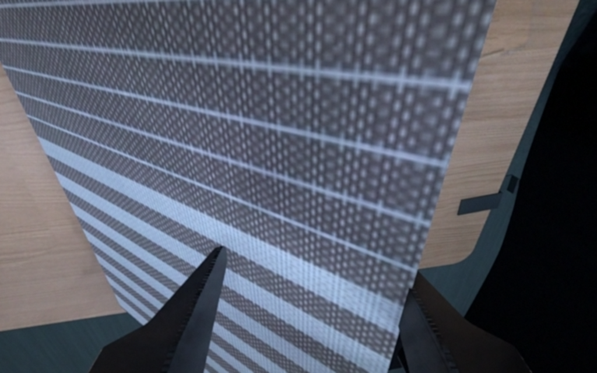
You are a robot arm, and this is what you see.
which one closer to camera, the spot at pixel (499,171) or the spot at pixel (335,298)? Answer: spot at pixel (335,298)
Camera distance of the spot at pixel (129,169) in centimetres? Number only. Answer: 11.7
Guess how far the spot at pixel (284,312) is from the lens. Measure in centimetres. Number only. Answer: 9.9
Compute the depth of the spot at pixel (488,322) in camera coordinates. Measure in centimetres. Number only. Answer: 145.7
